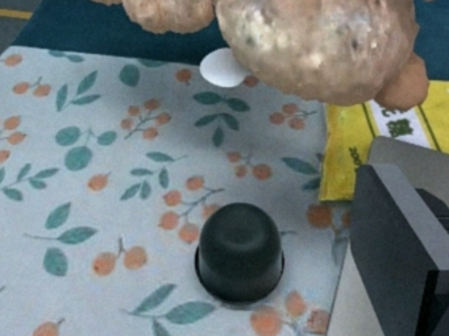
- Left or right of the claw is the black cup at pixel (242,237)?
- Right, that's it.
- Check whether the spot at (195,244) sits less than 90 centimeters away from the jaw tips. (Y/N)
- Y.
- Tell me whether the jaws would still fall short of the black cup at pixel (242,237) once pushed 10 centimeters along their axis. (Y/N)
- Y.
